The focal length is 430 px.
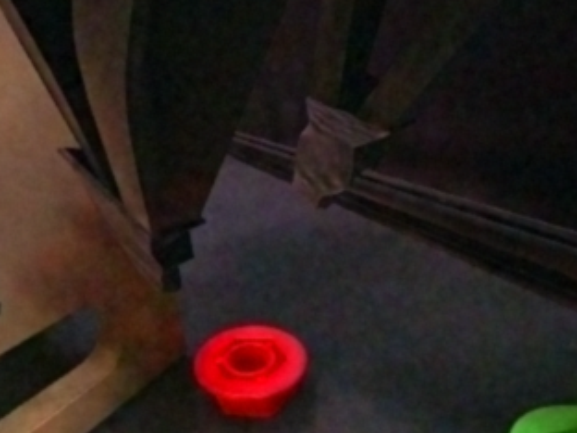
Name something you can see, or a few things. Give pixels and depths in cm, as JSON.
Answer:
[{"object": "red nut", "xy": [269, 367], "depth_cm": 12.5}]

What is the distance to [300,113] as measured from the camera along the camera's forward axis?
0.359m

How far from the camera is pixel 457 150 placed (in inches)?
9.29

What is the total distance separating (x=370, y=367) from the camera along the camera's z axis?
0.471 feet

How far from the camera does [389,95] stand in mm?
116

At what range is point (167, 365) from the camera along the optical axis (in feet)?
0.467

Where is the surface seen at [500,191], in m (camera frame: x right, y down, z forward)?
(0.088, -0.007, 0.225)

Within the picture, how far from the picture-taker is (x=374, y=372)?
0.141 m

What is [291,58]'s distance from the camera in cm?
35.4

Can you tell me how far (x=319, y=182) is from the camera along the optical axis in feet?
0.434

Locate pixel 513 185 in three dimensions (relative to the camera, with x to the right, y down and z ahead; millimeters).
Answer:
(90, -9, 219)
